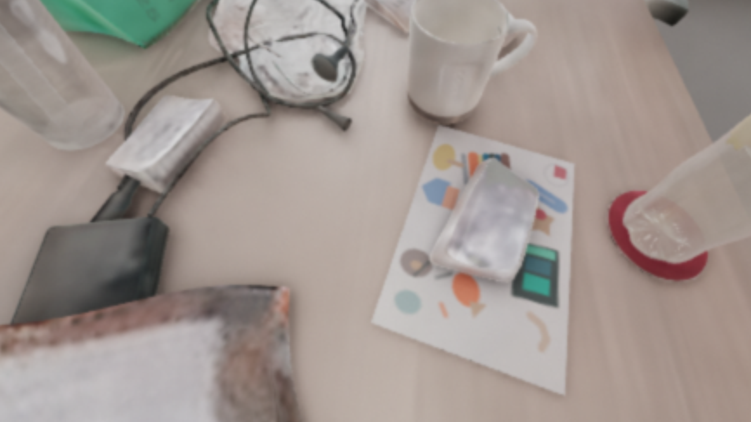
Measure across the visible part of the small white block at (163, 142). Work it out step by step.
Real size ≈ 9.7 cm
Endpoints: (133, 177), (203, 99)
Size in the image = √((203 - 133)² + (177 - 99)²) = 105 px
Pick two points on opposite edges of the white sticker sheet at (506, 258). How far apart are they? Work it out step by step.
Real size ≈ 14.7 cm
Endpoints: (406, 224), (568, 279)
Size in the image = √((568 - 406)² + (279 - 224)²) = 171 px
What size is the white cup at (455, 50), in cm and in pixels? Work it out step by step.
Real size ≈ 9.9 cm
Endpoints: (411, 7), (487, 81)
Size in the image = √((487 - 411)² + (81 - 7)²) = 106 px
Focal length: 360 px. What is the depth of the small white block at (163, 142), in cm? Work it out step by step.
Distance = focal length · real size / size in the image = 360 · 9.7 / 105 = 33.3 cm
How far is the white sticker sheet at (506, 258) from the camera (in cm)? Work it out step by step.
Distance = focal length · real size / size in the image = 360 · 14.7 / 171 = 30.9 cm
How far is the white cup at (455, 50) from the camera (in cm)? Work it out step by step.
Distance = focal length · real size / size in the image = 360 · 9.9 / 106 = 33.6 cm
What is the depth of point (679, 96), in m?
0.435
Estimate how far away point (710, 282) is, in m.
0.313
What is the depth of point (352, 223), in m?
0.324
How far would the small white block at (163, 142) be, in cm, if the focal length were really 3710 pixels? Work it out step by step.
Distance = focal length · real size / size in the image = 3710 · 9.7 / 105 = 342.7 cm
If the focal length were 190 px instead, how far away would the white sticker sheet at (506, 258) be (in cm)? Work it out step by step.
Distance = focal length · real size / size in the image = 190 · 14.7 / 171 = 16.3 cm
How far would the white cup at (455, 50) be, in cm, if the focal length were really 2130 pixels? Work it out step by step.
Distance = focal length · real size / size in the image = 2130 · 9.9 / 106 = 198.9 cm
